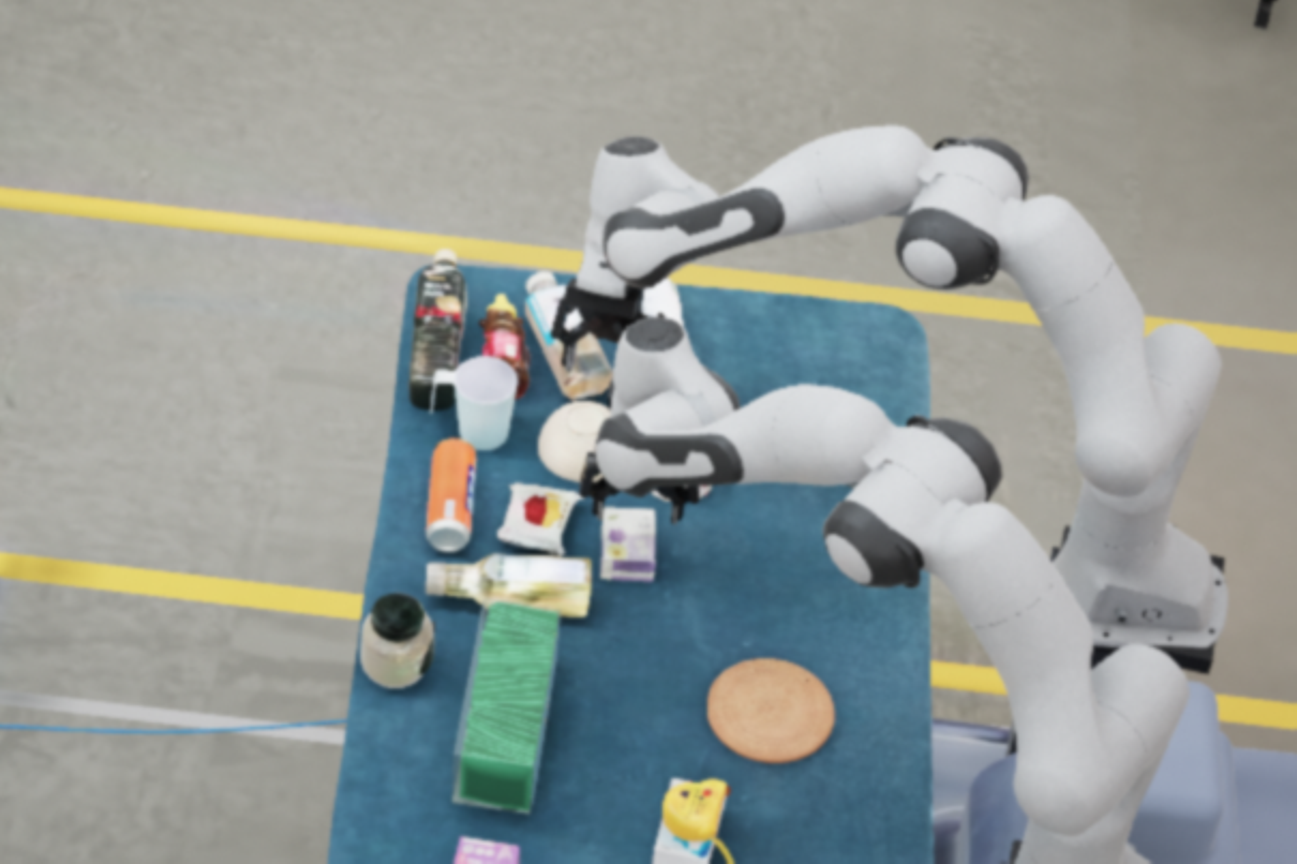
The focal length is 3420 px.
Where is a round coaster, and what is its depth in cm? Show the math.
Position in the image: (753, 725)
Edges: (707, 710), (833, 710)
Size in pixels = 833 − 707 = 126 px
Actual size ≈ 15.3 cm
Distance from the camera = focal length × actual size / size in pixels = 3420 × 15.3 / 126 = 415.3 cm
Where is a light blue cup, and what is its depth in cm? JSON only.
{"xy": [481, 404], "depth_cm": 436.5}
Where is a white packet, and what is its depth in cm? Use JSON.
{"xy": [541, 524], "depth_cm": 431.9}
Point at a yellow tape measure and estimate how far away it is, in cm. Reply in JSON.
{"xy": [702, 815], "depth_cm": 394.9}
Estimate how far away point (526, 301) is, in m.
4.58
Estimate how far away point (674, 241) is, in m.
4.12
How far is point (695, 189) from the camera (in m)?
4.22
